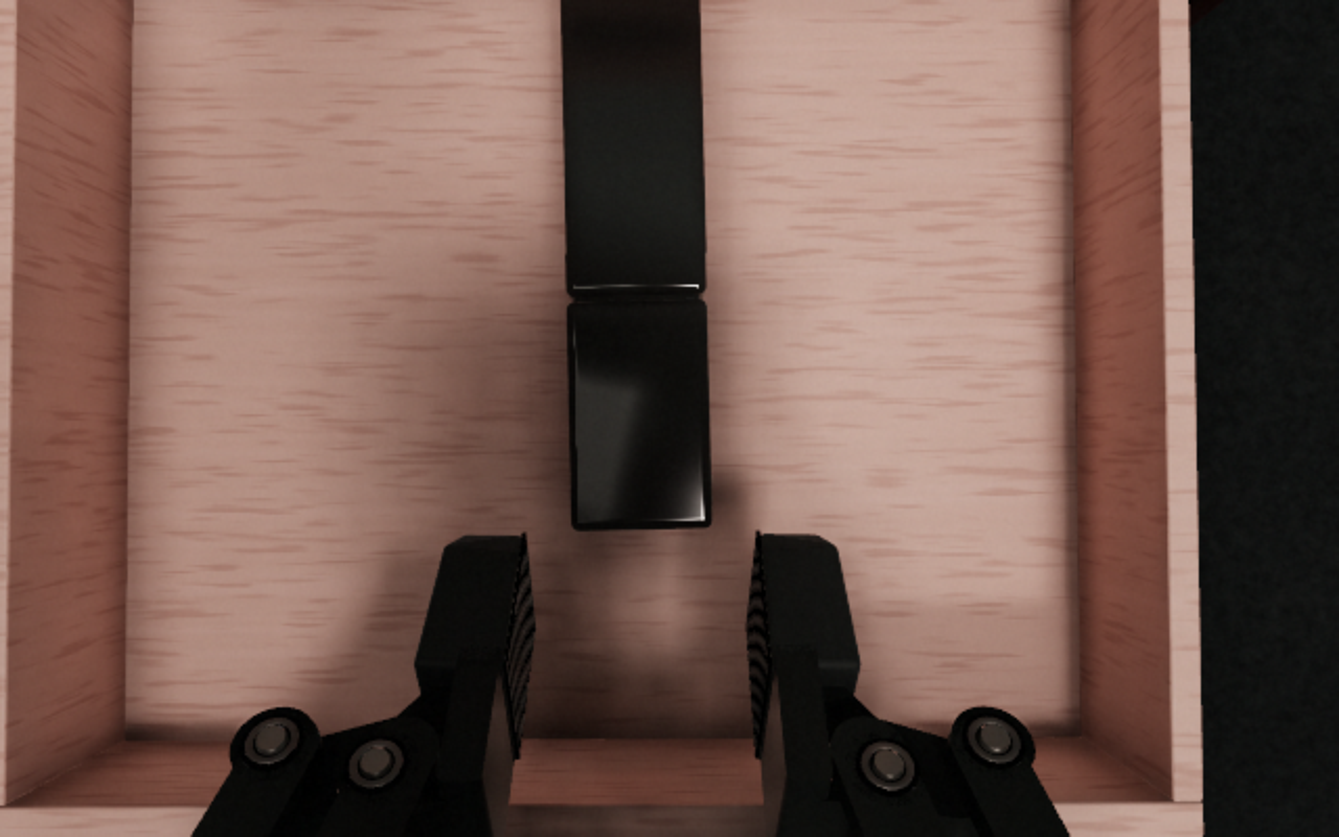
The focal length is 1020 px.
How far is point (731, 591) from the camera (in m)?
0.16
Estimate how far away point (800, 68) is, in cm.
16.1
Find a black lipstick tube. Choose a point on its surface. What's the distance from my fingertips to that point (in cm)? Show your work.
Where the fingertips would meet: at (641, 567), depth ≈ 11.8 cm
Black lipstick tube: at (609, 375), depth ≈ 13.9 cm
Ahead = object depth − fingertip depth = 13.9 − 11.8 = 2.1 cm
Right of the fingertips ≈ -0.5 cm
Down from the fingertips ≈ -2.3 cm
Distance = √(ahead² + right² + down²) = √(2.1² + (-0.5)² + (-2.3)²) = 3.2 cm
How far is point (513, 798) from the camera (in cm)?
13.2
